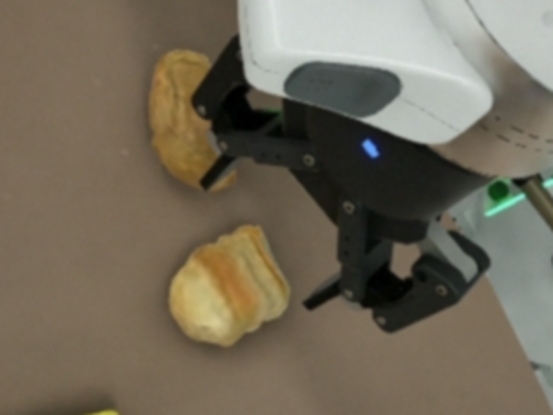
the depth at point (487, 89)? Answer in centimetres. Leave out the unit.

22.9

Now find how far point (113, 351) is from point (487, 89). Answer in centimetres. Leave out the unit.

28.5

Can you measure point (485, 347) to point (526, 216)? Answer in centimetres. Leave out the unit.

16.9

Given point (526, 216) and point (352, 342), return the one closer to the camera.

point (352, 342)

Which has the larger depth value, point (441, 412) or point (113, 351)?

point (441, 412)

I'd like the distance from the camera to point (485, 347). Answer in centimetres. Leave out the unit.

54.6

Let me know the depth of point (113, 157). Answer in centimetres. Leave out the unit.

48.8

